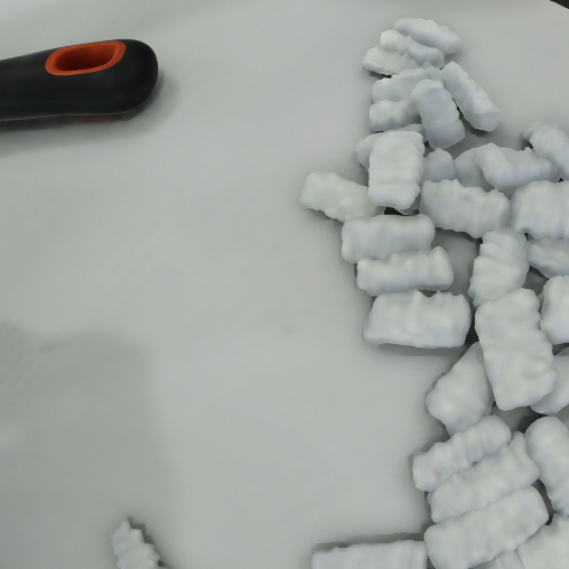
**Question:** I want to know how far the point at column 216, row 311 is from the camera. Don't use digits.
**Answer:** One hundred fifty-three millimetres

**Question:** Between the point at column 371, row 188 and the point at column 35, row 261, which is at greater depth?
**Answer:** The point at column 35, row 261

**Question:** What's the range from the camera to the point at column 541, row 100? Don't use digits.
**Answer:** One hundred fifty-eight millimetres

**Question:** Between the point at column 139, row 450 and the point at column 216, row 311, how far is it? Don't use digits.
**Answer:** Forty-eight millimetres

**Question:** How far would I have to move to get from the point at column 146, row 357 to the point at column 234, row 502 in a straight line? Don't use digits.
**Answer:** Fifty-one millimetres

**Question:** Let me know the depth of the point at column 146, row 357. Don't use digits.
**Answer:** One hundred fifty-one millimetres

**Question:** Please determine how far apart the point at column 541, row 100 and the point at column 35, row 261 are. Don't use digits.
**Answer:** One hundred ninety-seven millimetres

